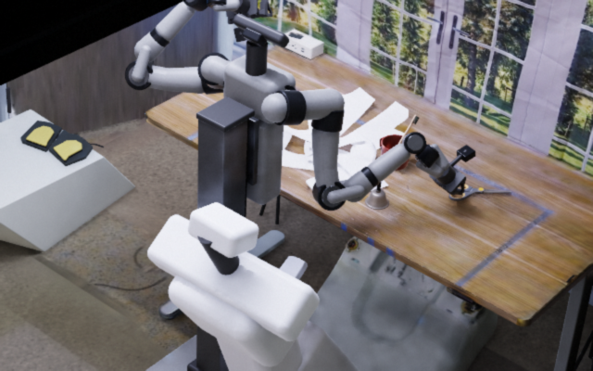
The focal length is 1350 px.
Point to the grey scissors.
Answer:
[468, 189]

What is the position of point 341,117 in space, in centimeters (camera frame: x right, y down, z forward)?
(12.6, -19.1, 378.3)

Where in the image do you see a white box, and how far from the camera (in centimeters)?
(314, 45), 472.1 centimeters

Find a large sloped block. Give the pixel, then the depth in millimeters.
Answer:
(41, 214), 5078 millimeters

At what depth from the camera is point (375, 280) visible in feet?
15.802

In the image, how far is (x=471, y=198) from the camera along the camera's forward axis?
409.0 centimetres

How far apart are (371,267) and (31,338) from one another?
1.230 m

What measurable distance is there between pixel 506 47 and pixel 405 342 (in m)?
1.101

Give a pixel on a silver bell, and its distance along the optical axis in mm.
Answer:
(373, 201), 4018 mm

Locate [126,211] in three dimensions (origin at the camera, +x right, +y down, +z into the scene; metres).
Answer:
(-0.682, 0.106, 5.410)

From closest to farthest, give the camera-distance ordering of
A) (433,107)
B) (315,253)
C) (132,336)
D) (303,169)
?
(303,169)
(433,107)
(132,336)
(315,253)

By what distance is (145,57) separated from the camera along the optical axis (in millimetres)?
3975

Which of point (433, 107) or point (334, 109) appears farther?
point (433, 107)

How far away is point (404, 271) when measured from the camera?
4.805 metres

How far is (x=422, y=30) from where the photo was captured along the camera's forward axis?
4.394 m

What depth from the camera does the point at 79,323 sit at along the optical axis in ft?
15.903

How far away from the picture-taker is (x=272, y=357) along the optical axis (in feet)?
12.677

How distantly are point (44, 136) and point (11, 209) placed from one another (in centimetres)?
41.5

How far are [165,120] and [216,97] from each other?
8.58 inches

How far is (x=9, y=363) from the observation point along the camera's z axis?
466.1 centimetres
